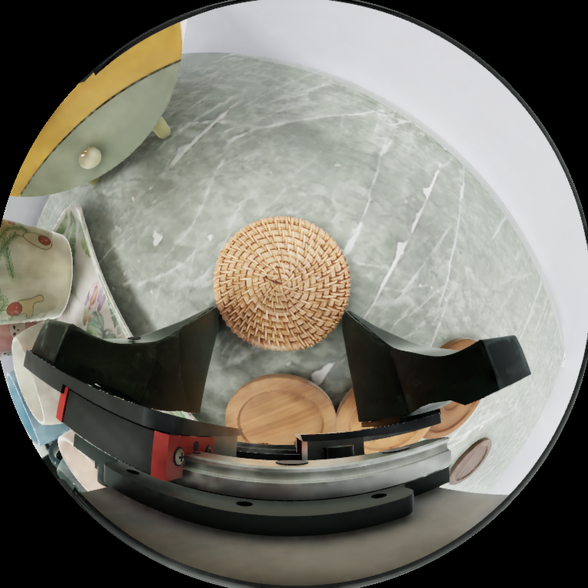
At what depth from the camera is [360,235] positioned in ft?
0.502

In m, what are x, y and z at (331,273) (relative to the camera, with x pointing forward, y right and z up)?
(0.146, 0.027, 0.014)

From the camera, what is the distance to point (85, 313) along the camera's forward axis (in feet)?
0.453

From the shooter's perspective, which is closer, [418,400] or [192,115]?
[418,400]

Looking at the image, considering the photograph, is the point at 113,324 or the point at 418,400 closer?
the point at 418,400

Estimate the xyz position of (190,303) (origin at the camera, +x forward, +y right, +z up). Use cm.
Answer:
(14.9, -8.2, -0.8)

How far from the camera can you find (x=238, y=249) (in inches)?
5.68

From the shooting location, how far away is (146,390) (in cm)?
6.1

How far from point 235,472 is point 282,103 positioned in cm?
26.1

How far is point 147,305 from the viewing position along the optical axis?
14.8 centimetres

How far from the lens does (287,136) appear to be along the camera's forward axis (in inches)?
5.99

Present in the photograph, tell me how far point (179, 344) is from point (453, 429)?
0.866 feet

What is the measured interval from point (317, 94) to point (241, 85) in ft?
0.302

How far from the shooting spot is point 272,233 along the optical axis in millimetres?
145

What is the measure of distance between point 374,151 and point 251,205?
12.7cm

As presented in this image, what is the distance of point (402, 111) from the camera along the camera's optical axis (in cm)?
15.6

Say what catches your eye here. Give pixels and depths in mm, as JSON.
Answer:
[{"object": "brown coaster", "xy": [463, 457], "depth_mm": 149}, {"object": "woven tan coaster", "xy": [278, 299], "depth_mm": 145}]

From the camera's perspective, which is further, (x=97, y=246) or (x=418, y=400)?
(x=97, y=246)
